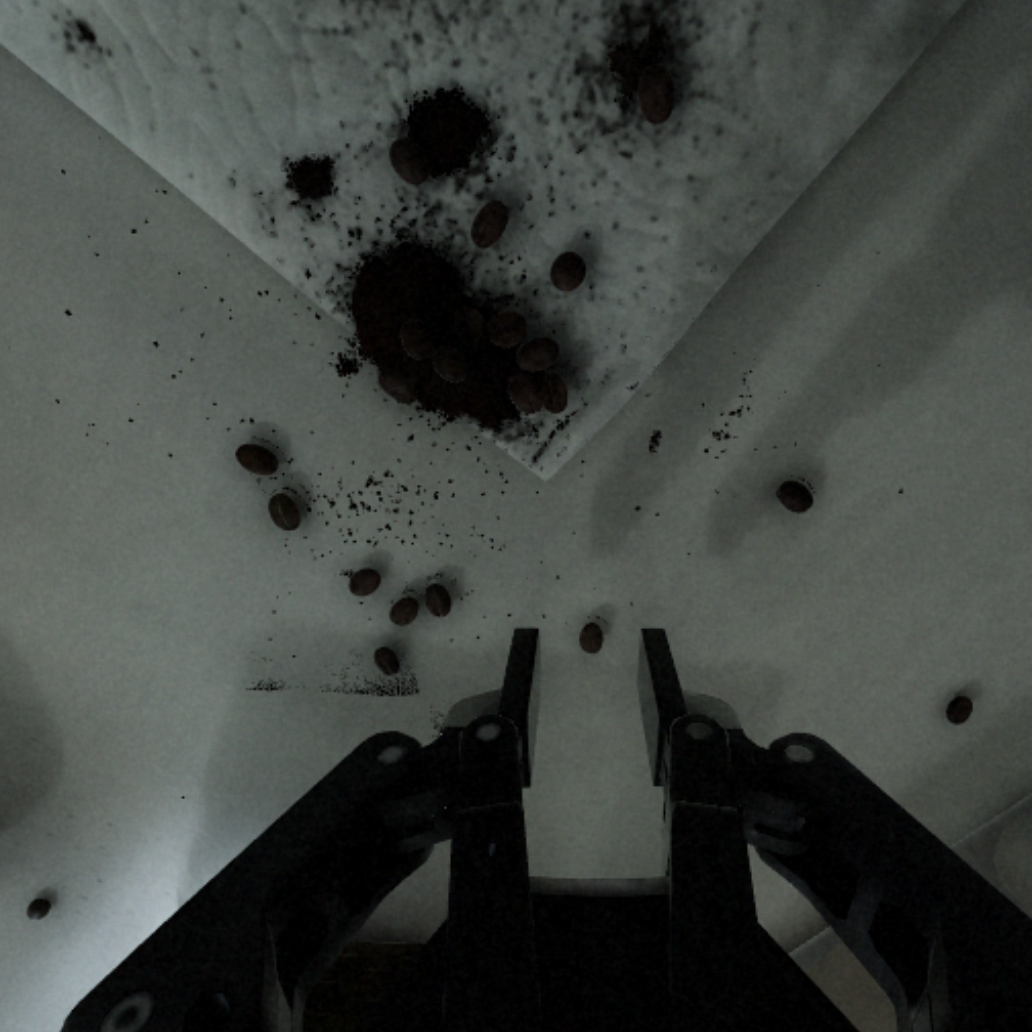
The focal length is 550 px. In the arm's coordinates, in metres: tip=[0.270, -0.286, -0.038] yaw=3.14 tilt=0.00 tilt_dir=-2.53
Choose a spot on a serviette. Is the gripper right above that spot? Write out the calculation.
Serviette: at (750, 127)
Where the gripper would land: (587, 628)
Error right in the image ≈ 0.036 m
Error up in the image ≈ 0.130 m
Image right, in the arm's axes = (cos(yaw), sin(yaw)) = (cos(3.14), sin(3.14)) = (-1.000, 0.002)
Image up, in the arm's axes = (-sin(yaw), cos(yaw)) = (-0.002, -1.000)
Move = error right * image right + error up * image up = 0.036 * (-1.000, 0.002) + 0.130 * (-0.002, -1.000) = (-0.036, -0.130) m
Target = tip + move = (0.270, -0.286) + (-0.036, -0.130) = (0.234, -0.416) m
Distance to move = sqrt((-0.036)^2 + (-0.130)^2) = 0.135 m
Lined up (within 0.02 m)? 0.135 >= 0.02, so no
